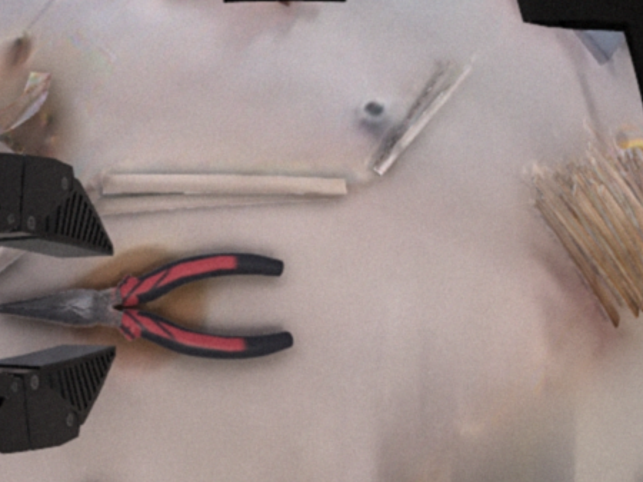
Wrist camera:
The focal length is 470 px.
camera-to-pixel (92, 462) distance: 20cm
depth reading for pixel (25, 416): 11cm
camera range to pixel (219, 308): 26cm
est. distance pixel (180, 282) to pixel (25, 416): 13cm
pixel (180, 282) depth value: 24cm
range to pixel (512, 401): 34cm
